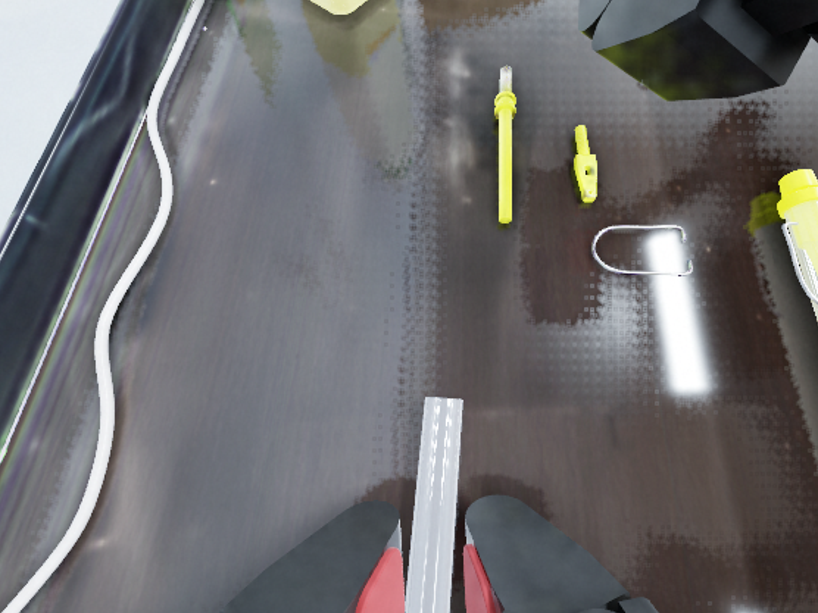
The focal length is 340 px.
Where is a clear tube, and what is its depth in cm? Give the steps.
Pixel: (430, 550)
Edge pixels: (413, 523), (454, 527)
Size in the image = sqrt((454 - 413)^2 + (527 - 523)^2) = 41 px
Physical size ≈ 1.8 cm
Depth = focal length * physical size / size in the image = 340 * 1.8 / 41 = 14.9 cm
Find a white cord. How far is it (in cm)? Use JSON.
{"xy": [119, 288], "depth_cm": 19.2}
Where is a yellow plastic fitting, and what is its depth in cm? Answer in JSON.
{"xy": [589, 160], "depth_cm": 21.4}
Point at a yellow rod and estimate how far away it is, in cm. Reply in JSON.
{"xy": [502, 113], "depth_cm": 22.4}
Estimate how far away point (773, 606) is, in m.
0.144
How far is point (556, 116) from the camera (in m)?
0.235
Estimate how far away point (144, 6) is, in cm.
24.7
